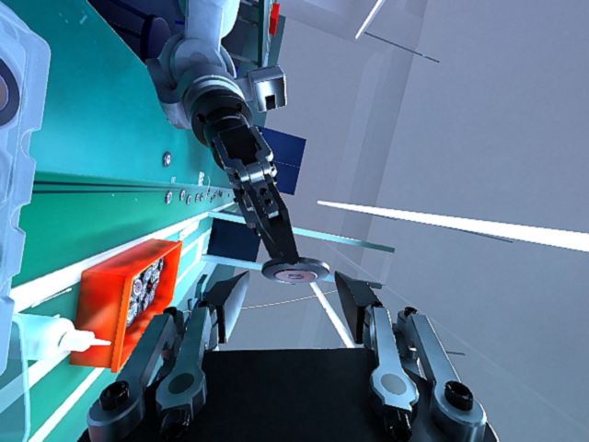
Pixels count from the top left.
depth to the glue bottle located at (39, 344) ... 28.8 centimeters.
end effector lateral offset to the glue bottle located at (39, 344) ... 32.8 centimeters left.
end effector aim correction toward point (48, 167) ... 36.0 centimeters left and 8.9 centimeters up.
planar end effector move to point (172, 88) ... 14.9 centimeters left and 18.1 centimeters up.
TCP lateral offset to point (40, 356) ... 33.0 centimeters left.
point (172, 88) forward distance from tips along the gripper's axis ... 14.1 centimeters.
